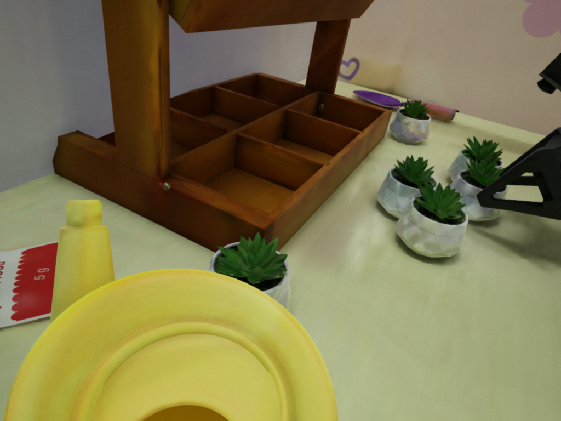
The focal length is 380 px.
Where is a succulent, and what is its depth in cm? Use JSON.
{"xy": [417, 119], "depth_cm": 61.4}
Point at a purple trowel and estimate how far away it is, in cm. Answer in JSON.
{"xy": [378, 97], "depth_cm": 83.3}
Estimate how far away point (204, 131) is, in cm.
47.2
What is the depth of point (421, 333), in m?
0.293
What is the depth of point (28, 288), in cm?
26.8
